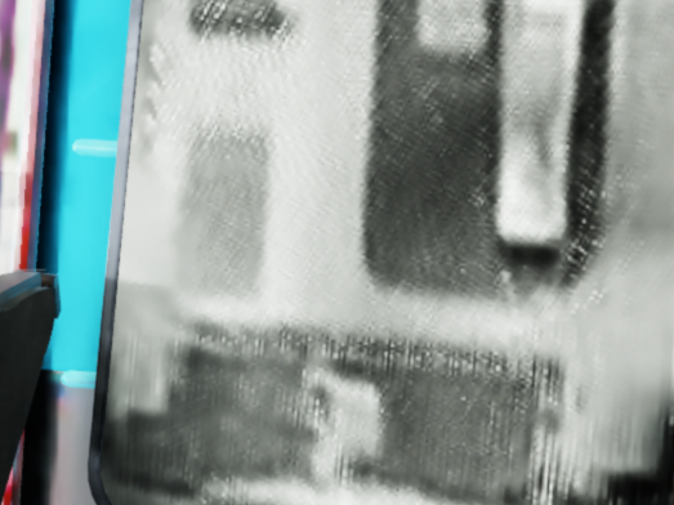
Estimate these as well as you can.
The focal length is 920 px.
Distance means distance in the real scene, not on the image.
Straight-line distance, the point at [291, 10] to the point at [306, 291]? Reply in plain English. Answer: Roughly 3.4 centimetres.
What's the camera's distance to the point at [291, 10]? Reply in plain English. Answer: Close to 11.2 centimetres.
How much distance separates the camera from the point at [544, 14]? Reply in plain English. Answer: Close to 11.3 centimetres.
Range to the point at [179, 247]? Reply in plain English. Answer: It's roughly 11.0 centimetres from the lens.
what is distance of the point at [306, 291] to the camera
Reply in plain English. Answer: About 11.0 centimetres from the camera.
